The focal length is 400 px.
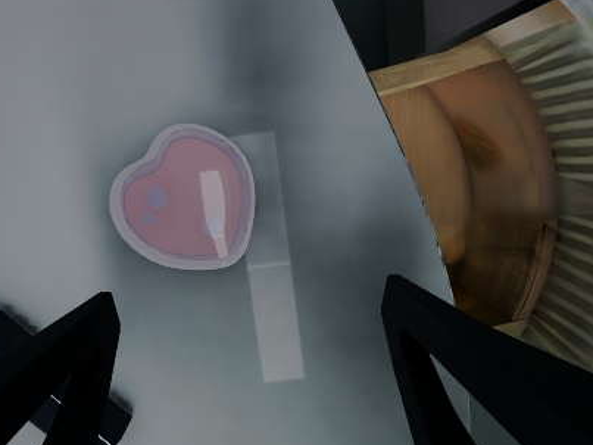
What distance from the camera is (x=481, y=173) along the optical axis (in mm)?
389

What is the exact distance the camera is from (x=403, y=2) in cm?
71.6

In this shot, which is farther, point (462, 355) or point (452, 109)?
point (452, 109)

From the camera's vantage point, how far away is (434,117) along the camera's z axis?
1.314ft

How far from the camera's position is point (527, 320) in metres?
0.336

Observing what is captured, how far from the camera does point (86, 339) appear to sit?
0.088 meters

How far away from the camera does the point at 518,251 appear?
0.348 m

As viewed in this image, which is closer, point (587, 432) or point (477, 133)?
point (587, 432)

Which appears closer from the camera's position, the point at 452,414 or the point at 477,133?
the point at 452,414

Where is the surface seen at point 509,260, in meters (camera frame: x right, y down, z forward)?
(0.181, 0.033, 0.358)

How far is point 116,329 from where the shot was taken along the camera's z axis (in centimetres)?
10.8

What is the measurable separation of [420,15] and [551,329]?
0.531 metres

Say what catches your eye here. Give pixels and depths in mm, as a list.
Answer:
- pink heart-shaped container (168, 209): 142 mm

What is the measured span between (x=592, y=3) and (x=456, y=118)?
0.536 feet

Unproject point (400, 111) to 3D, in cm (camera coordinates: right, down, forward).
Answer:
(9.9, -10.6, 39.6)

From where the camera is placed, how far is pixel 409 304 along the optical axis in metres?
0.096

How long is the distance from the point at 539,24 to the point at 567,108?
2.48 inches

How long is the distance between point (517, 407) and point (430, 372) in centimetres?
3.9
